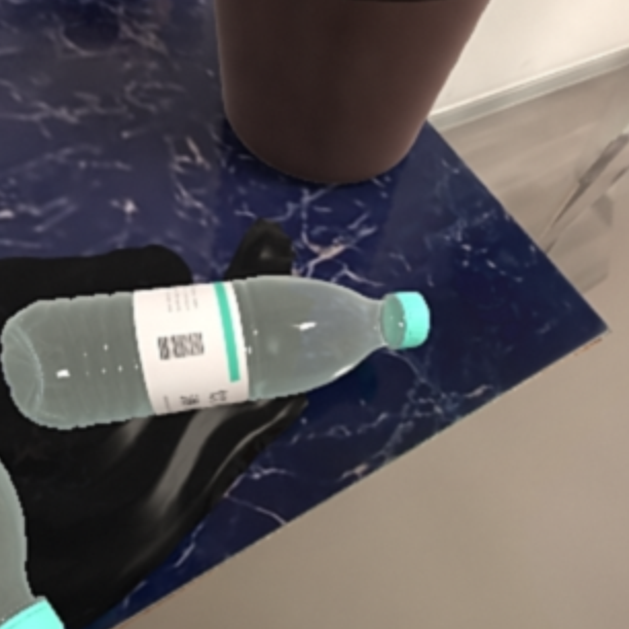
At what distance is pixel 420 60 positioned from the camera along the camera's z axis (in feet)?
0.983

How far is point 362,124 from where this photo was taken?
12.78 inches

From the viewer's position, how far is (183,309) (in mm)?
204

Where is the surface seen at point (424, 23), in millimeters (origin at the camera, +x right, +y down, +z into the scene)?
(54, -142, 279)

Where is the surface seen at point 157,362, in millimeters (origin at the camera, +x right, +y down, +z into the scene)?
(-73, 26, 193)

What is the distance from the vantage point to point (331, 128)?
325 millimetres

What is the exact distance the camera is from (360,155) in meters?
0.348

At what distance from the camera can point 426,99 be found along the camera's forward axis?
1.109 ft

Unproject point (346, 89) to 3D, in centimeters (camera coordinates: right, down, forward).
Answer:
(1.5, -12.3, 30.2)

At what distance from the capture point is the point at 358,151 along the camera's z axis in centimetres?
34.4

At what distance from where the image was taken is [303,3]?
26.8cm

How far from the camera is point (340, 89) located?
0.302m
